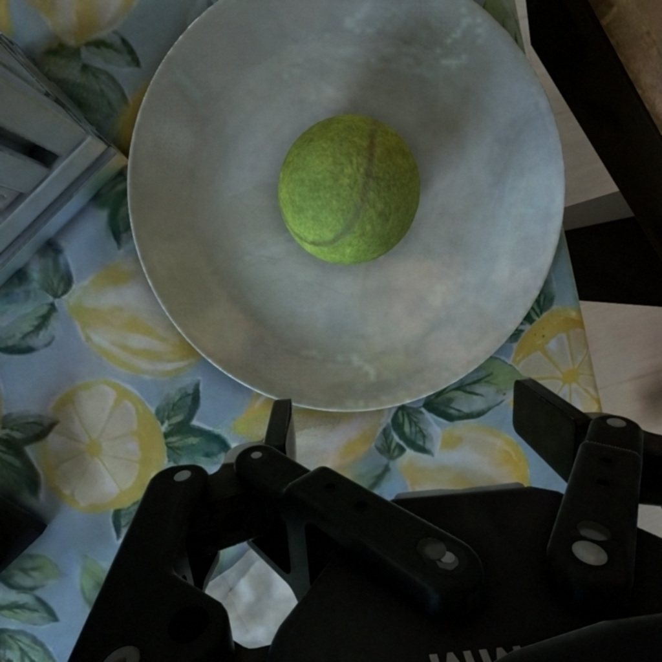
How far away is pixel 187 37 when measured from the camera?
0.193 metres

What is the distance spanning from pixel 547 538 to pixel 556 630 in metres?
0.020

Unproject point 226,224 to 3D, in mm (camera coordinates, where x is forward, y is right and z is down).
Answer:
(221, -57, -58)

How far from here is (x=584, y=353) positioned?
248 millimetres

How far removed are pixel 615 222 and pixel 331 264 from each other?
1.045ft

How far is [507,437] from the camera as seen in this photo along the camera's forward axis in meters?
0.252

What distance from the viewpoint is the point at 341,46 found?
0.210 meters

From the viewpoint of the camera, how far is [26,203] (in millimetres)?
188

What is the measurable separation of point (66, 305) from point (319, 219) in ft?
0.536

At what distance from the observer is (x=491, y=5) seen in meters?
0.223

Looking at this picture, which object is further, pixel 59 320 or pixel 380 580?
pixel 59 320

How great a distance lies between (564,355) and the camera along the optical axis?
24.8cm

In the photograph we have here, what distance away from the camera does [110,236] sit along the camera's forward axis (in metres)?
0.230

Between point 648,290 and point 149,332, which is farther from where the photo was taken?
point 648,290

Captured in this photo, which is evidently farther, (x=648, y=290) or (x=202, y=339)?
(x=648, y=290)

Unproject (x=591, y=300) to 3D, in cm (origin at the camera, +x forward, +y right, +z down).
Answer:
(50.7, 32.4, -3.8)

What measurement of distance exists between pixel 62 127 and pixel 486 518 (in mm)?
209
